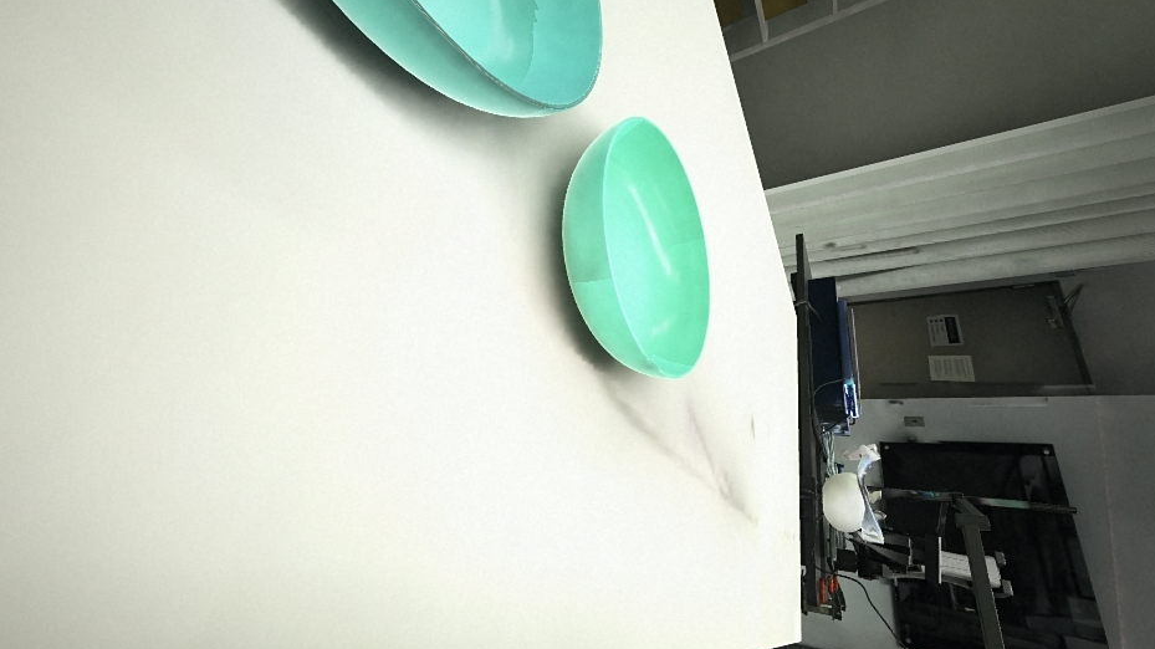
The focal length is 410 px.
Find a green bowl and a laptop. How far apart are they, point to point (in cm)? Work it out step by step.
Green bowl: pixel (645, 254), depth: about 30.3 cm
Laptop: pixel (847, 373), depth: about 131.6 cm
Offset in the image plane: about 68.3 cm
Depth offset = 131.6 - 30.3 = 101.3 cm
Total distance = sqrt(offset in the image plane^2 + depth offset^2) = sqrt(68.3^2 + 101.3^2) = 122.2 cm
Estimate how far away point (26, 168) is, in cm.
7.7
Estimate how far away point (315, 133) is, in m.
0.12
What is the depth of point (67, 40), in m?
0.08
